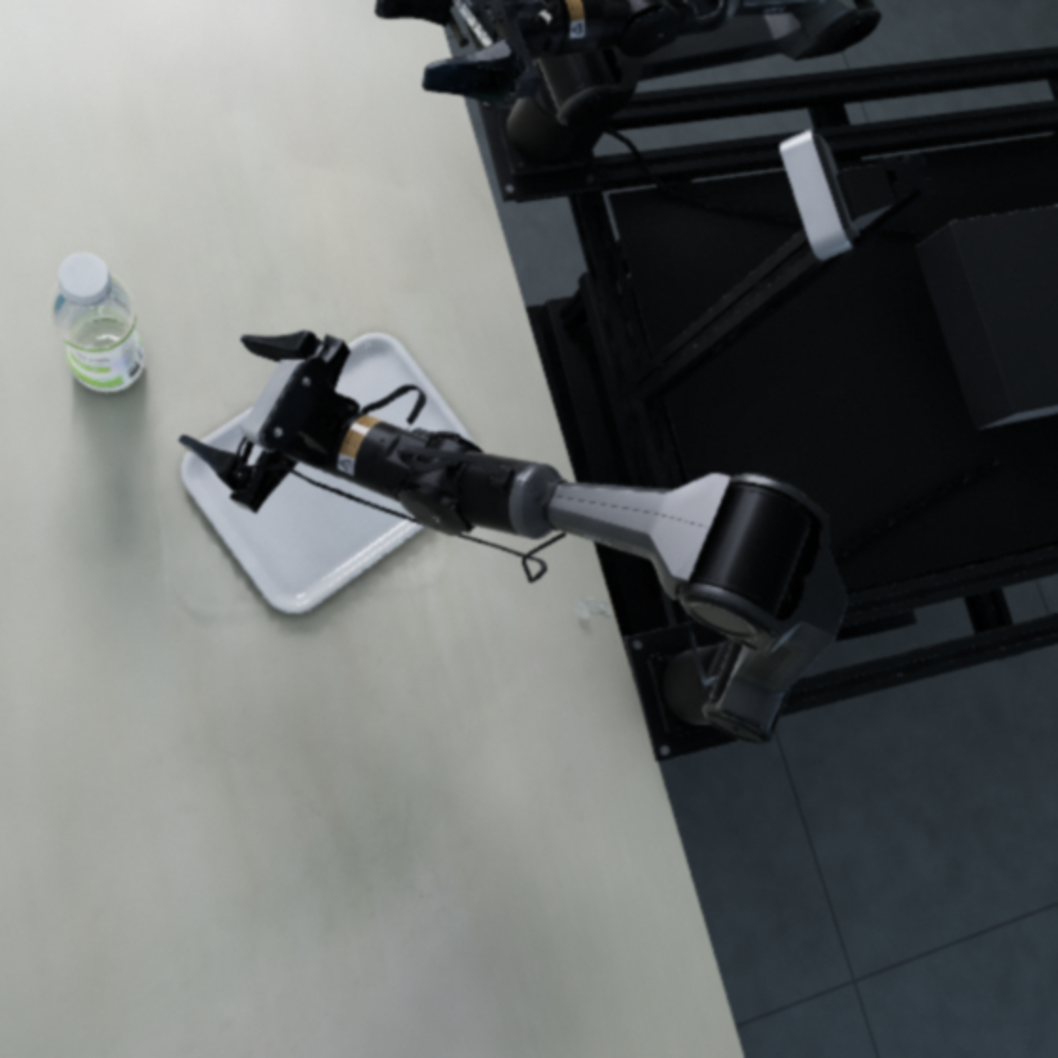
The z-distance from the camera to the clear bottle at (120,356) is 103.0 cm.
The physical width of the white bottle cap comes out to 4.0 cm.
